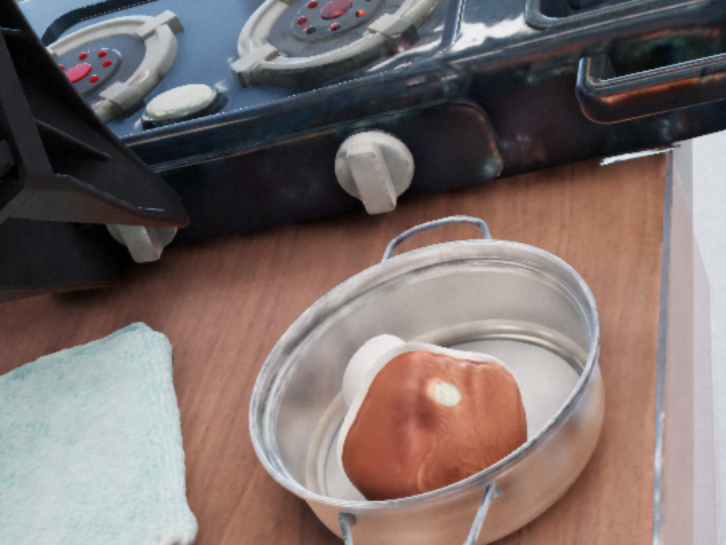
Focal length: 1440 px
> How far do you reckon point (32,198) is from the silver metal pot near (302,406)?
106 mm
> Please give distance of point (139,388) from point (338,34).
149 mm
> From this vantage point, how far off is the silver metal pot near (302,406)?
416 mm
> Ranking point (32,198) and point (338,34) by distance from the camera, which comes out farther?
point (338,34)
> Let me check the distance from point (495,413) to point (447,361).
18 mm
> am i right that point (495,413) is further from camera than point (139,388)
no
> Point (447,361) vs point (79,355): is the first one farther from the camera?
no
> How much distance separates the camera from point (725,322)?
1445 mm
